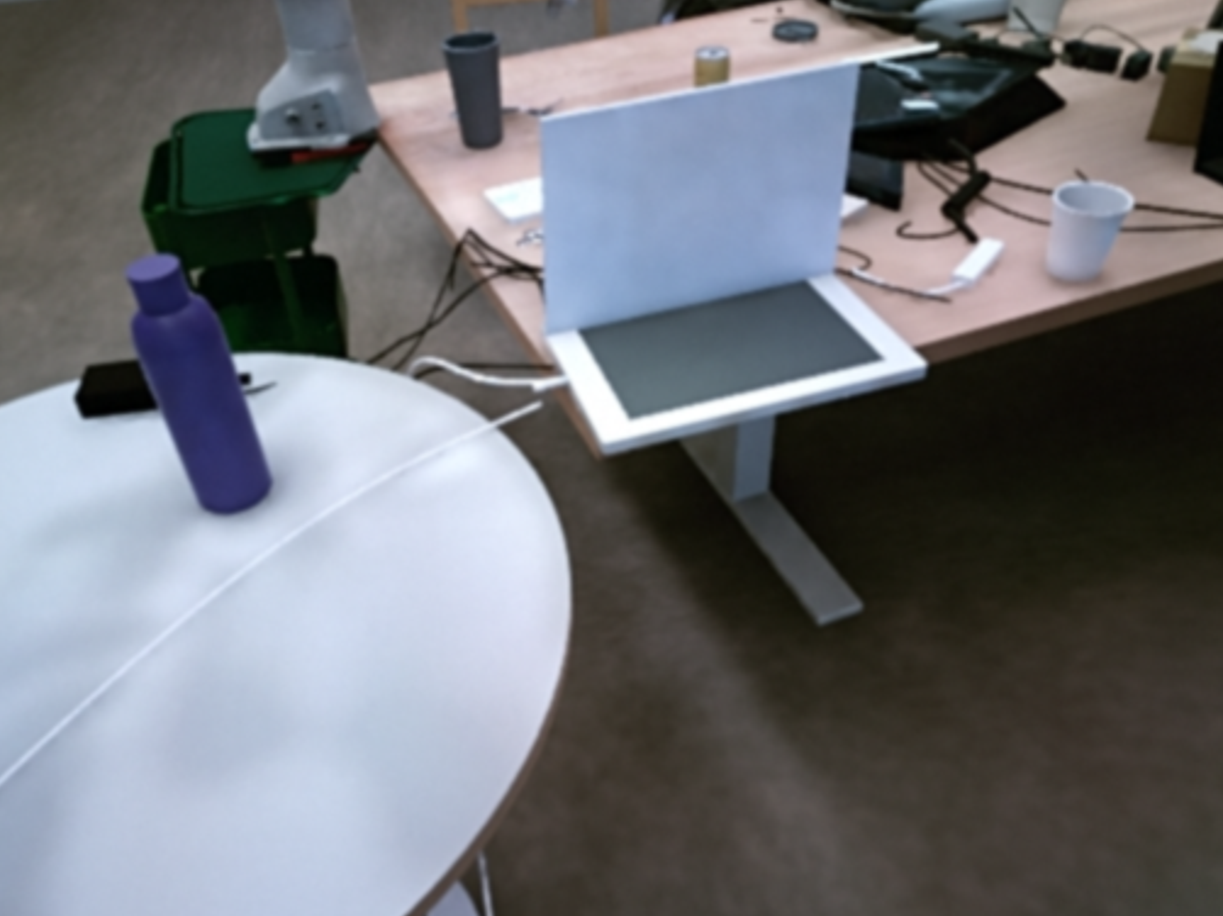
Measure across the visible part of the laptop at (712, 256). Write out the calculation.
Physical size ≈ 35.6 cm
Opposite edges: (676, 92), (748, 418)
Size in pixels = √((748 − 676)² + (418 − 92)²) = 334 px
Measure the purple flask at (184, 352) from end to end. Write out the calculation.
Physical size ≈ 25.1 cm
Opposite edges: (146, 257), (246, 508)
Size in pixels = √((246 − 146)² + (508 − 257)²) = 270 px
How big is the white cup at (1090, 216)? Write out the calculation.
Physical size ≈ 11.4 cm
Opposite edges: (1084, 279), (1094, 182)
Size in pixels = √((1094 − 1084)² + (279 − 182)²) = 98 px
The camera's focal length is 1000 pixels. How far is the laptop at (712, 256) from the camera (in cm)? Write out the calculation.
Distance from the camera = focal length × physical size ÷ size in pixels = 1000 × 35.6 ÷ 334 = 106.6 cm
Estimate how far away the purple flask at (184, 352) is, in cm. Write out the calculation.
Distance from the camera = focal length × physical size ÷ size in pixels = 1000 × 25.1 ÷ 270 = 93.0 cm
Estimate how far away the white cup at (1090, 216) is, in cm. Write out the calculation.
Distance from the camera = focal length × physical size ÷ size in pixels = 1000 × 11.4 ÷ 98 = 116.3 cm
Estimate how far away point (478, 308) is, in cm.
267.0
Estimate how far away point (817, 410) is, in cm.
223.3
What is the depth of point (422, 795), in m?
0.726
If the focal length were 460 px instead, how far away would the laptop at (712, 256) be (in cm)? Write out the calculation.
Distance from the camera = focal length × physical size ÷ size in pixels = 460 × 35.6 ÷ 334 = 49.0 cm
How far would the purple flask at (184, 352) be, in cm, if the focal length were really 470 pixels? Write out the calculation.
Distance from the camera = focal length × physical size ÷ size in pixels = 470 × 25.1 ÷ 270 = 43.7 cm
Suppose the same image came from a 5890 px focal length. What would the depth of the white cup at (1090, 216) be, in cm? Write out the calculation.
Distance from the camera = focal length × physical size ÷ size in pixels = 5890 × 11.4 ÷ 98 = 685.2 cm
